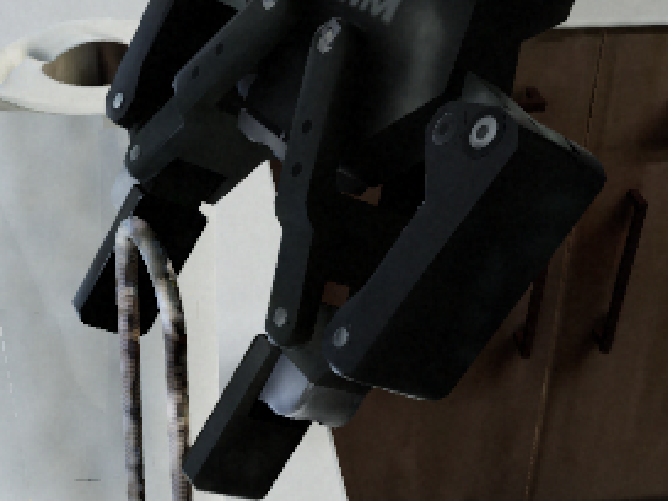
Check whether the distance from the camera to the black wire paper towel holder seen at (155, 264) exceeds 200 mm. yep
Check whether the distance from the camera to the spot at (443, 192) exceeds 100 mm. yep
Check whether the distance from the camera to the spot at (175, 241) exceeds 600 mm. nope
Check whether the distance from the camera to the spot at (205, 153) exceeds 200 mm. yep
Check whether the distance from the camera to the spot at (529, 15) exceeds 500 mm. nope
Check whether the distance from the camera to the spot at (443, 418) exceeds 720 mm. yep
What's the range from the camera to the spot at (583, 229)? 1530 mm
